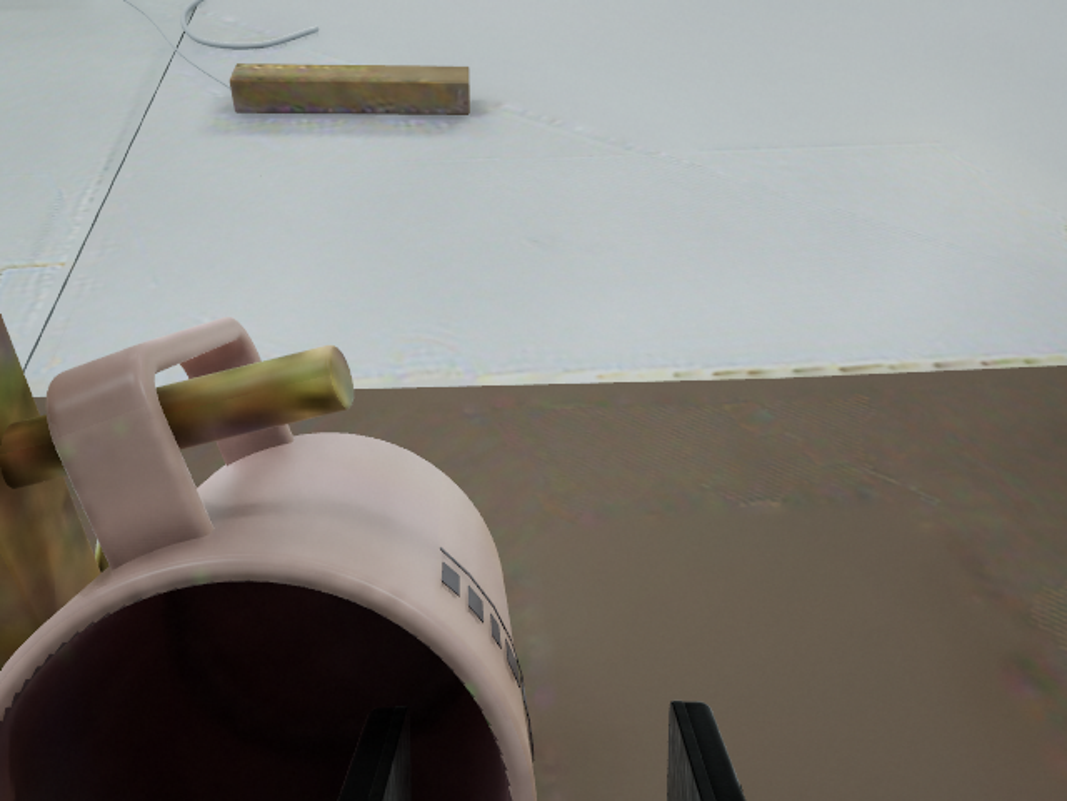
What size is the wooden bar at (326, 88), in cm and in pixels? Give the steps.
Physical size ≈ 17.6 cm
Edge pixels: (230, 88), (470, 90)
Apparent size = √((470 - 230)² + (90 - 88)²) = 240 px
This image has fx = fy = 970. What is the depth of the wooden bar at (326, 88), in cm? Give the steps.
Distance = focal length × physical size / apparent size = 970 × 17.6 / 240 = 71.1 cm
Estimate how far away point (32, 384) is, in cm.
49.7
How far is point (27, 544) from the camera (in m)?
0.154
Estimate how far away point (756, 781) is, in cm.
34.9
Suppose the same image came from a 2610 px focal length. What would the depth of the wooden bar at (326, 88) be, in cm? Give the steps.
Distance = focal length × physical size / apparent size = 2610 × 17.6 / 240 = 191.4 cm
